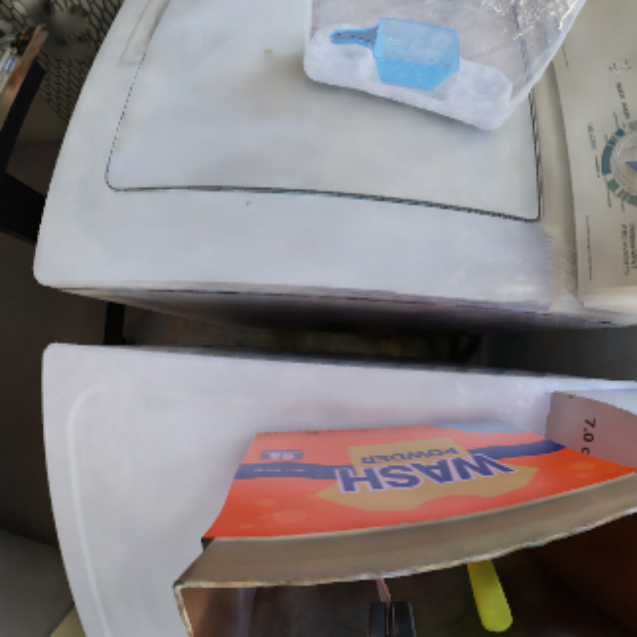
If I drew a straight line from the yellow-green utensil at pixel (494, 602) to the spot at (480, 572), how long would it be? approx. 2.4 cm
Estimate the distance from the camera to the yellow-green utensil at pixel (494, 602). approx. 16.9 cm
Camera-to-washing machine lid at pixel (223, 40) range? approx. 34.0 cm
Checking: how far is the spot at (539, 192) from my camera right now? approx. 33.8 cm
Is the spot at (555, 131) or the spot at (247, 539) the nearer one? the spot at (247, 539)
